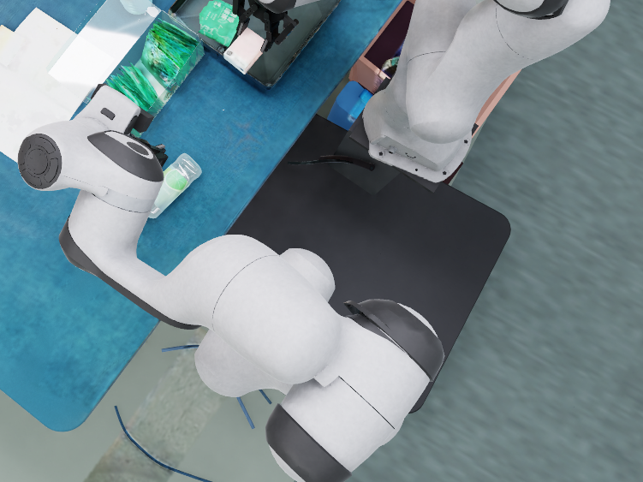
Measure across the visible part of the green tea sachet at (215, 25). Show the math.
Real size ~ 8.5 cm
Endpoints: (210, 38), (226, 3)
Apparent size = sqrt((226 - 210)**2 + (38 - 3)**2) = 38 px
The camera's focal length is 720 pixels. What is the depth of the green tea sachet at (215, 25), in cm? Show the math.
Distance = focal length * real size / apparent size = 720 * 8.5 / 38 = 161.1 cm
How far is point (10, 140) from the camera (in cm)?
149.5
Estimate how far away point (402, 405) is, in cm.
73.1
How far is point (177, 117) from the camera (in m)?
1.497
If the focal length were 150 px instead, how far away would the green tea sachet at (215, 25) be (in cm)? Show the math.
Distance = focal length * real size / apparent size = 150 * 8.5 / 38 = 33.6 cm
